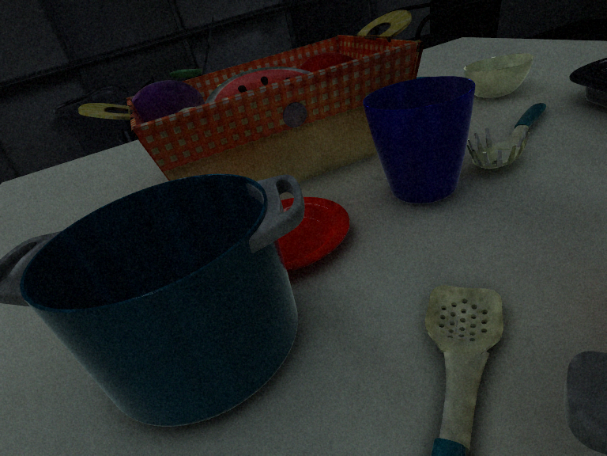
### Do you think the blue cup at pixel <431, 169> or the surface at <273, 380> is closer to the camera?
surface at <273, 380>

### Do you think the slotted utensil at pixel <461, 354> or the cream bowl at pixel <485, 80> is closer to the camera?
slotted utensil

### Do you think the pasta server at pixel <514, 139> or the surface at <154, 322> is closer to the camera?
surface at <154, 322>

### Do you think the surface at <276, 347> or the teal pot at pixel <203, 323> is closer to the camera?
teal pot at pixel <203, 323>

### Do you think the surface at <344, 163> or the surface at <571, 148> is closer to the camera?
surface at <571, 148>

### Do you think the surface at <557, 63> or the surface at <315, 423> is closer to the camera?
surface at <315, 423>

